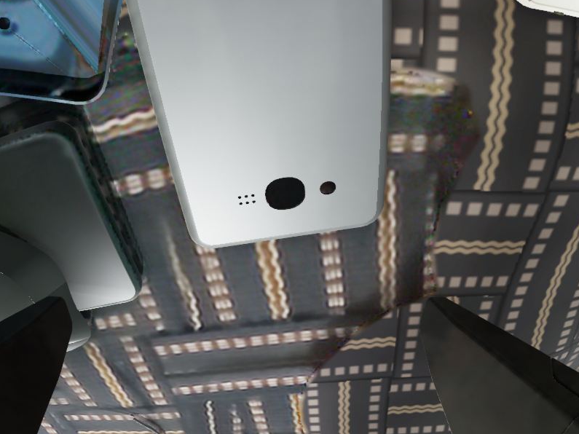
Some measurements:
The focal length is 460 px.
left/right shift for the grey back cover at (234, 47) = 0.3 cm left.
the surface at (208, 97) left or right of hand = Left.
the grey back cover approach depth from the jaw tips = 5.2 cm.
